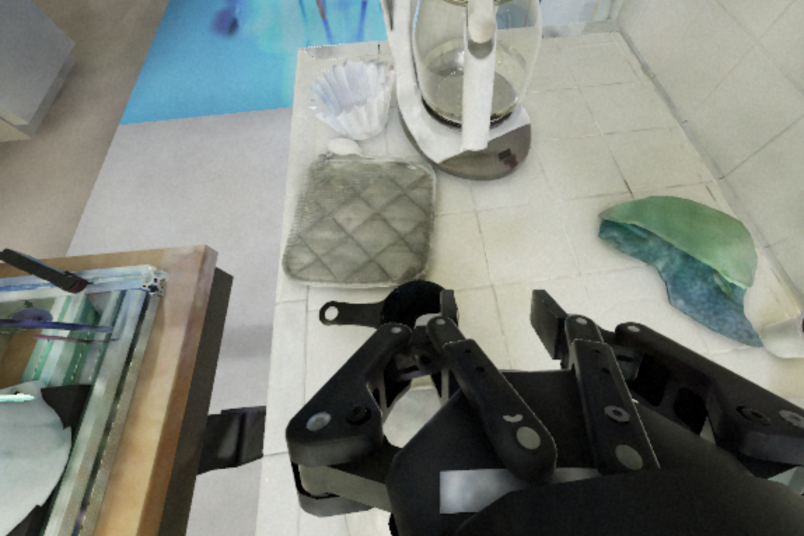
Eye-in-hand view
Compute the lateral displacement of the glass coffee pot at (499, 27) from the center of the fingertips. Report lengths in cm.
Close to 2.9 cm right.
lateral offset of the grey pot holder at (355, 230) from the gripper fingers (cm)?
I'd say 14.1 cm left.
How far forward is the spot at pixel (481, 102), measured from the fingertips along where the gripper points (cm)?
That'd be 16.0 cm.
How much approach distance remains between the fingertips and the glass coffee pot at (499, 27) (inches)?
Approx. 7.2 in.
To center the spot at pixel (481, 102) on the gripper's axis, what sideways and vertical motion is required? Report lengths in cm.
It's 1.0 cm right and 13.8 cm up.
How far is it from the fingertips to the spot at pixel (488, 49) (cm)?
About 24.1 cm straight-line.
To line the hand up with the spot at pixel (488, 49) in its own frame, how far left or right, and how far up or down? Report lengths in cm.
Move 1.5 cm right and 18.2 cm up.
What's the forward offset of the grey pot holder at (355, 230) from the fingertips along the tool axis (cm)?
I'd say 22.0 cm.
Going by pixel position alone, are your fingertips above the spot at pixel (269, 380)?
Yes.
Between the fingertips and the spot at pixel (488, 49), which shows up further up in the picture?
In the picture, the spot at pixel (488, 49) appears further up.
